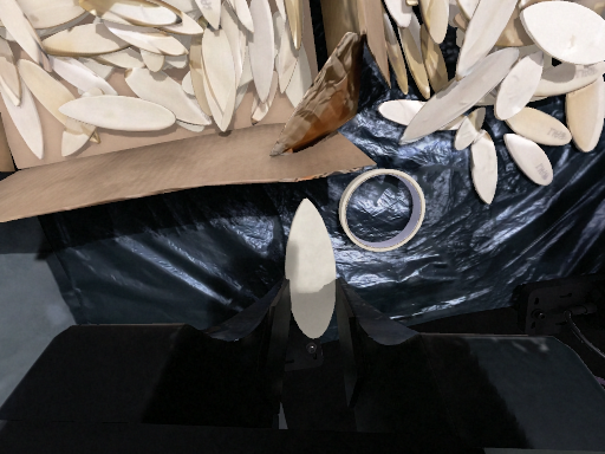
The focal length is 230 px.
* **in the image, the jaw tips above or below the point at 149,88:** Below.
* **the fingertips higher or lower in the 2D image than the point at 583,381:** Higher.
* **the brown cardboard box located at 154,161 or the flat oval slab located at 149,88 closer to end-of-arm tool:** The brown cardboard box.
